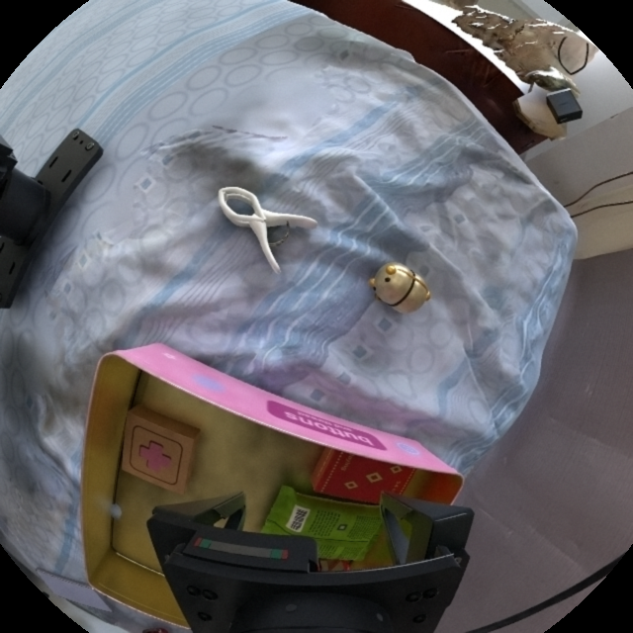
the gold animal figurine at (389, 282) depth along approach from the jaw tips: 3 cm
gap fingertips the brown cardboard box at (151, 436): 13 cm
the white plastic clip relative to gripper: 4 cm to the left / 20 cm up / 2 cm forward
end effector line-up move for the gold animal figurine at (389, 282): 6 cm to the right / 15 cm up
gripper nearer the spot at pixel (480, 173) vs the spot at pixel (298, 396): the spot at pixel (298, 396)
fingers to the spot at pixel (427, 165) forward along the gripper's axis: 6 cm
the spot at pixel (427, 165) lateral offset from the gripper axis: 12 cm to the right
